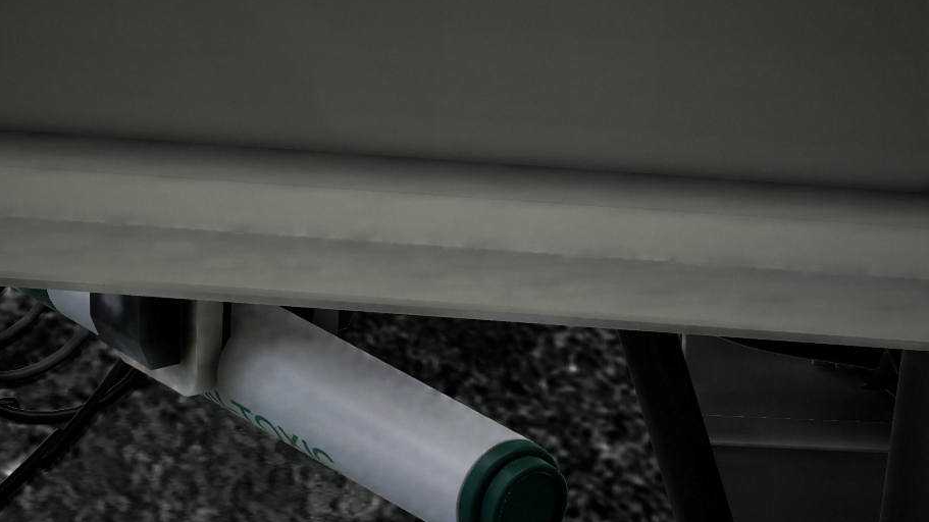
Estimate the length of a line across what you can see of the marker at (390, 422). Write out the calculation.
Physical size ≈ 1.7 cm
Edges: (358, 483), (415, 378)
Apparent size = sqrt((415 - 358)^2 + (483 - 378)^2) = 119 px
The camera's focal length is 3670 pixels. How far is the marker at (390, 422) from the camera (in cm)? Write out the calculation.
Distance from the camera = focal length * physical size / apparent size = 3670 * 1.7 / 119 = 52.4 cm
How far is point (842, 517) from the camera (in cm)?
124.6
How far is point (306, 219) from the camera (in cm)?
40.2
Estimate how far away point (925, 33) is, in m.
0.382
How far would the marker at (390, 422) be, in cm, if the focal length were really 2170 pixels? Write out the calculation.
Distance from the camera = focal length * physical size / apparent size = 2170 * 1.7 / 119 = 31.0 cm
